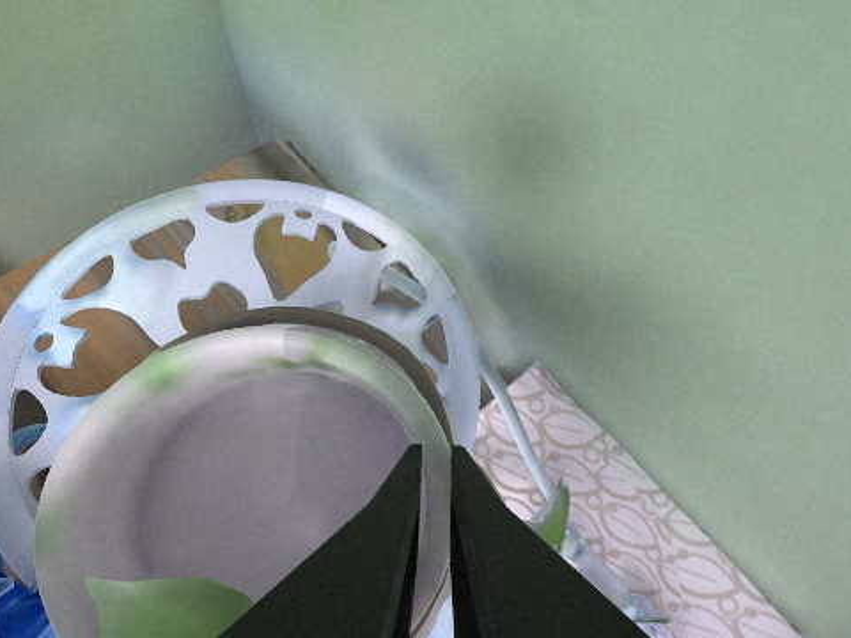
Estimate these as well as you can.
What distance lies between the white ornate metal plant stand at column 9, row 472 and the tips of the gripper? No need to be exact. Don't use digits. seven inches
